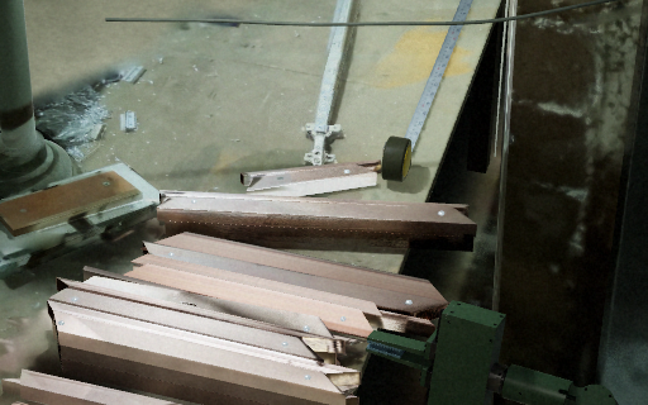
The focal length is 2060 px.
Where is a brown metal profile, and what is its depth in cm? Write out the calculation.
Pixel: (329, 268)
Edge pixels: (169, 237), (437, 290)
Span in the image = √((437 - 169)² + (290 - 237)²) = 273 px
Physical span ≈ 37.3 cm
Depth = focal length · physical span / span in the image = 2060 · 37.3 / 273 = 281.5 cm
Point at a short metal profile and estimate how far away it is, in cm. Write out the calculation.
Pixel: (265, 182)
Edge pixels: (248, 186), (376, 174)
Span in the image = √((376 - 248)² + (186 - 174)²) = 129 px
Physical span ≈ 18.3 cm
Depth = focal length · physical span / span in the image = 2060 · 18.3 / 129 = 292.2 cm
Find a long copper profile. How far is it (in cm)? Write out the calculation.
Pixel: (281, 210)
Edge pixels: (156, 211), (477, 228)
Span in the image = √((477 - 156)² + (228 - 211)²) = 321 px
Physical span ≈ 43.4 cm
Depth = focal length · physical span / span in the image = 2060 · 43.4 / 321 = 278.5 cm
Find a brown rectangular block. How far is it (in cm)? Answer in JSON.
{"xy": [86, 201], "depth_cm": 282.6}
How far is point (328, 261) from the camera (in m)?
2.758
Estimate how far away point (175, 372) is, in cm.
254.9
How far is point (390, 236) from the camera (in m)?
2.797
